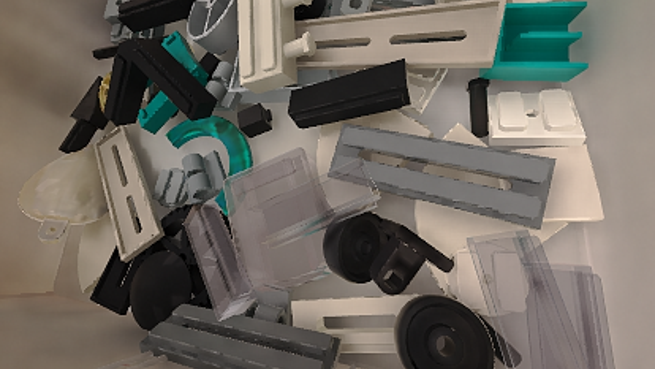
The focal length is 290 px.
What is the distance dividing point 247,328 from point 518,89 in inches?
3.79

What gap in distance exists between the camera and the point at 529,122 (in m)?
0.078

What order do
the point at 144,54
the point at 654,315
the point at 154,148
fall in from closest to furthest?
the point at 654,315, the point at 144,54, the point at 154,148

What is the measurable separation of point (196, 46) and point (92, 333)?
0.387 feet

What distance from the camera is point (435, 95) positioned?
94 mm

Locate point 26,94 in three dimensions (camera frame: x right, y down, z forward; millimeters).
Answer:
(-126, -38, 103)

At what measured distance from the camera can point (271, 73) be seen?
8.4 centimetres

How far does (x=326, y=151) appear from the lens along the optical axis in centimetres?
9.2

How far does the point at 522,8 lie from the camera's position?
7.7cm

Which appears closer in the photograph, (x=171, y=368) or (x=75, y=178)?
(x=171, y=368)

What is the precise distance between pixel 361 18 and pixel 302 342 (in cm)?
8.8

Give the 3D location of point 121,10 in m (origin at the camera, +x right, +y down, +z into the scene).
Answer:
(-0.092, -0.076, 0.114)

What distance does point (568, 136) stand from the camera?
73mm

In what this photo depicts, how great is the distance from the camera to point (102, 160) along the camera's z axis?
0.113 metres

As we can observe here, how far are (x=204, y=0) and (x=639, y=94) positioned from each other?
0.412ft

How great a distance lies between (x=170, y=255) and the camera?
90 mm

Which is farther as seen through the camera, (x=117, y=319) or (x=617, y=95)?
(x=117, y=319)

